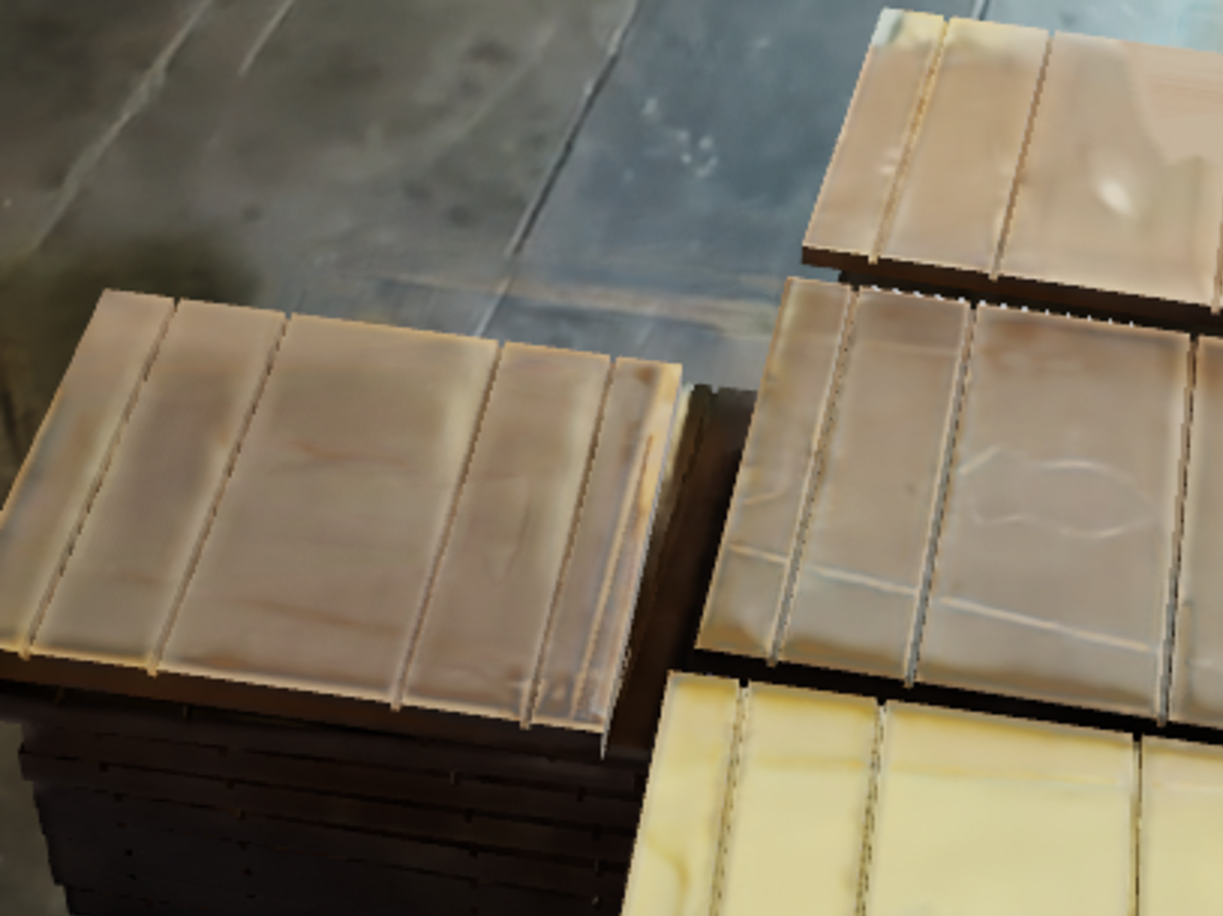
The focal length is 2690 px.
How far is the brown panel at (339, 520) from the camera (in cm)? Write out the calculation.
Physical size ≈ 13.7 cm
Edge pixels: (18, 476), (642, 563)
Size in pixels = √((642 - 18)² + (563 - 476)²) = 630 px
Depth = focal length × physical size / size in pixels = 2690 × 13.7 / 630 = 58.5 cm
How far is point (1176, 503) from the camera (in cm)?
57.2
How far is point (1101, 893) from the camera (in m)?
0.499
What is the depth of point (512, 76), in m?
1.338
